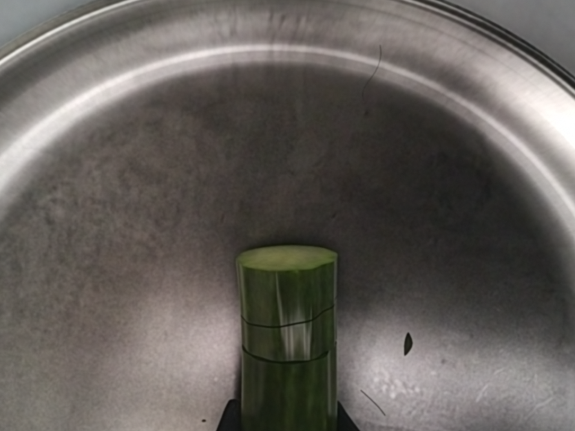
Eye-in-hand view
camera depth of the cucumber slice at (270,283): 6 cm.
